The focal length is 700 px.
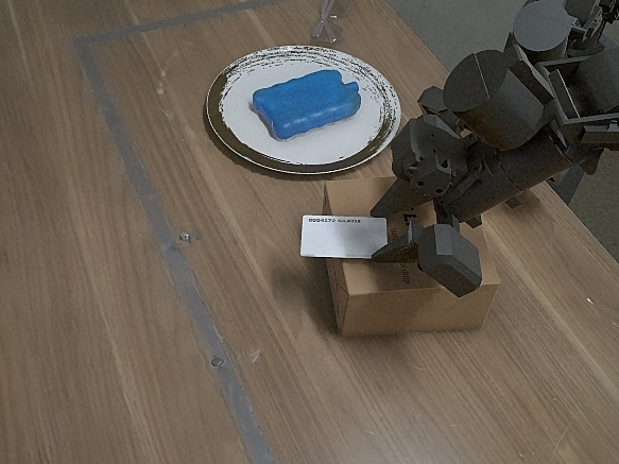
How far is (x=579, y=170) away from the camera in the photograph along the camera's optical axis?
1.24 meters

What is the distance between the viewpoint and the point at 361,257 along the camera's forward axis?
2.257 feet

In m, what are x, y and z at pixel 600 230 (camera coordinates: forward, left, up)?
(2.011, -0.828, 0.003)

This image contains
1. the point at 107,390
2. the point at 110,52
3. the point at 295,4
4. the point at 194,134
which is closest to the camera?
the point at 107,390

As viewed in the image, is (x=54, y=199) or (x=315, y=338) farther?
(x=54, y=199)

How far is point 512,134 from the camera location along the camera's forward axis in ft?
1.81

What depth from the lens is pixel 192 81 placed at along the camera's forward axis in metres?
1.00

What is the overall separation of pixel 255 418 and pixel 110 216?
1.022 feet

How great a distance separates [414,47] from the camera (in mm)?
1073

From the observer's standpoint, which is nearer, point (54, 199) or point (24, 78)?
point (54, 199)

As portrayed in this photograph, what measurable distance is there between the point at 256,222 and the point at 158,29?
1.360 ft

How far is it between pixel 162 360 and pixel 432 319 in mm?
279

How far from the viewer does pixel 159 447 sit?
65.6cm

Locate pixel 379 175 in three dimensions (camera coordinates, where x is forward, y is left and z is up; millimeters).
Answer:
(895, -89, 71)

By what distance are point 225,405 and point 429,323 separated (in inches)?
8.84

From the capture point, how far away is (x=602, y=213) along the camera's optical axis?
2054 millimetres

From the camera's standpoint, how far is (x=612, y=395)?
2.337 feet
